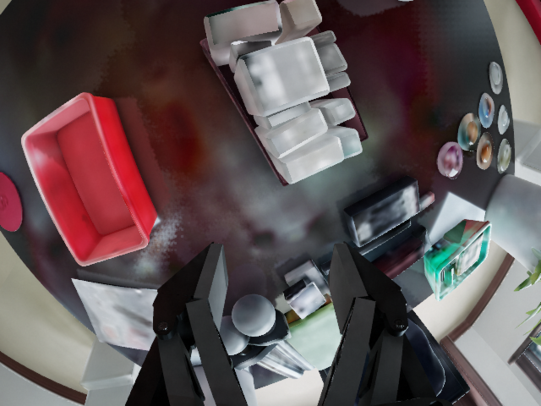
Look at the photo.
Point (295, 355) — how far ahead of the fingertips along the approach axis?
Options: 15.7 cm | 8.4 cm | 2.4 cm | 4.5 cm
8.4 cm
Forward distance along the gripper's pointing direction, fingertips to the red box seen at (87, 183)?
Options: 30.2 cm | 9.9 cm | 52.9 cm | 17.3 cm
9.9 cm
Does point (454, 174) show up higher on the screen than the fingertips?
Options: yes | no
yes
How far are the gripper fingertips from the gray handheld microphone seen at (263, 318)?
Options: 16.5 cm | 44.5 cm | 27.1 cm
16.5 cm
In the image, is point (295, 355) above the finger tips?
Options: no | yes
no
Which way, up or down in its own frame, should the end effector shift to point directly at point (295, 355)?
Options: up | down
down
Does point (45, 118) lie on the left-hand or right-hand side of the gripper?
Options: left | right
left
